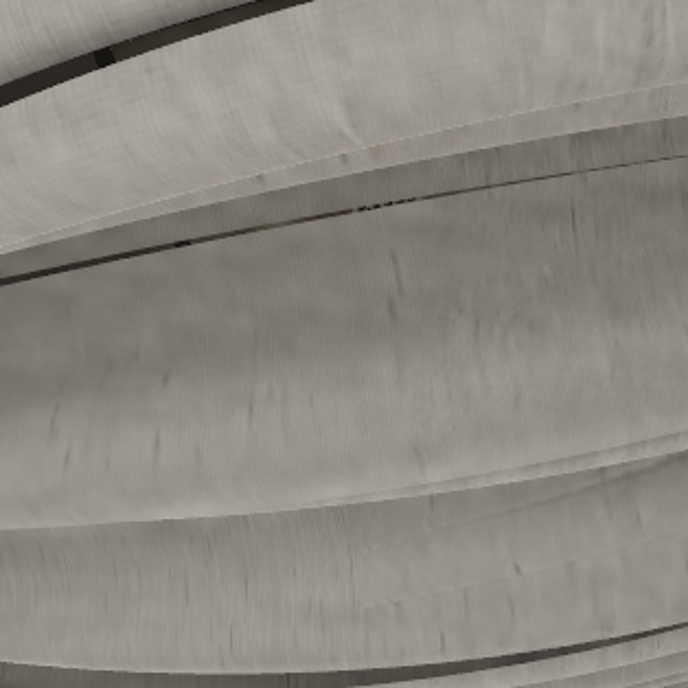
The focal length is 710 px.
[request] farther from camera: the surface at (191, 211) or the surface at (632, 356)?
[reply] surface at (191, 211)
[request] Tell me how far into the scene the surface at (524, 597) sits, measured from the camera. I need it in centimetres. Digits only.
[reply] 46.4
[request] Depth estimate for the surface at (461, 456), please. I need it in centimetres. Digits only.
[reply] 36.0
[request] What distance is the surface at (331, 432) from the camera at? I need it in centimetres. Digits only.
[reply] 36.8
